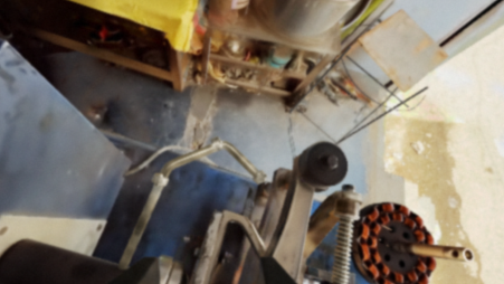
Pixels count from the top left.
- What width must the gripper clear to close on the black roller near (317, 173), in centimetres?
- about 3.5 cm
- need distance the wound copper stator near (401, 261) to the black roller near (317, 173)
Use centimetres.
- about 29.9 cm
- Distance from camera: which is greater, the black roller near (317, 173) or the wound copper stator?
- the wound copper stator
